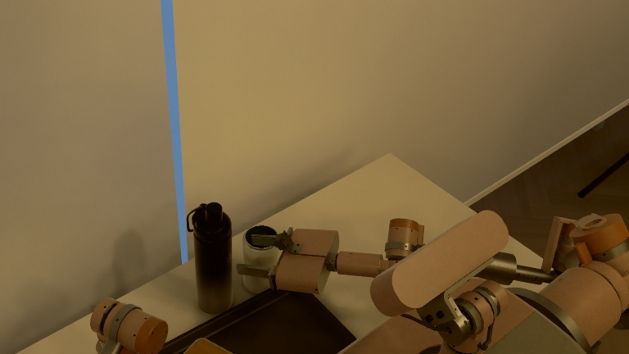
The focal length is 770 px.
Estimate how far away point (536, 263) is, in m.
1.756
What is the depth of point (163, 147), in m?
1.613
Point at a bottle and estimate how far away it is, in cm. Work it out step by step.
Pixel: (211, 255)
Edge pixels: (195, 273), (232, 272)
Apparent span = √((232 - 195)² + (273 - 272)²) = 37 px
Real span ≈ 7.2 cm
Distance = focal length · real span / apparent span = 770 · 7.2 / 37 = 149.8 cm
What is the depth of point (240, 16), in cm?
155.7
